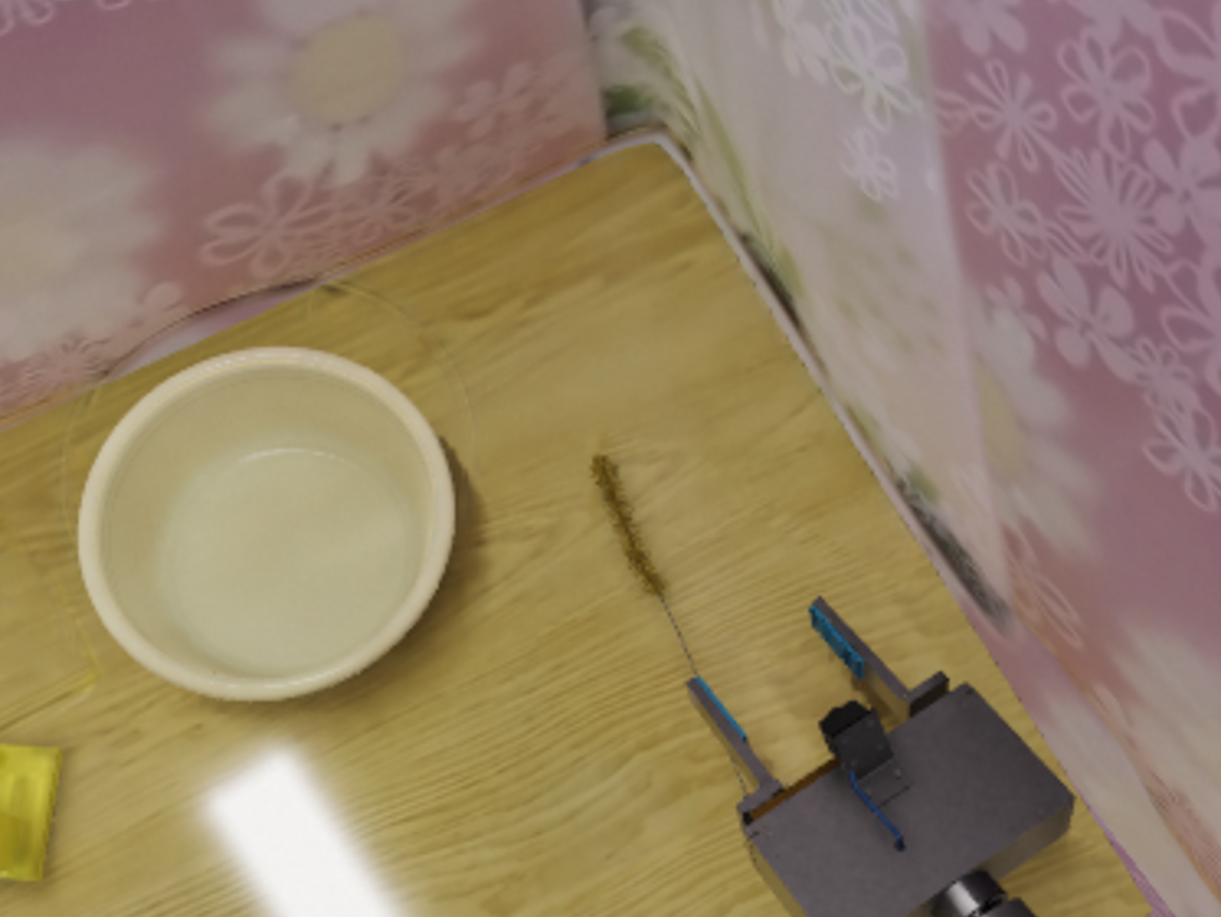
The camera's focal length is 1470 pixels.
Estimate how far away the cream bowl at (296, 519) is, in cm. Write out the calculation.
Real size: about 22.8 cm
Edge pixels: (79, 524), (454, 524)
Size in pixels = 454 - 79 = 375 px
Distance from the camera = focal length * real size / size in pixels = 1470 * 22.8 / 375 = 89.4 cm
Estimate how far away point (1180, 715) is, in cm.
78.9
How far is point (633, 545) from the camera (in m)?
0.957
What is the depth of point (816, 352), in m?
1.023
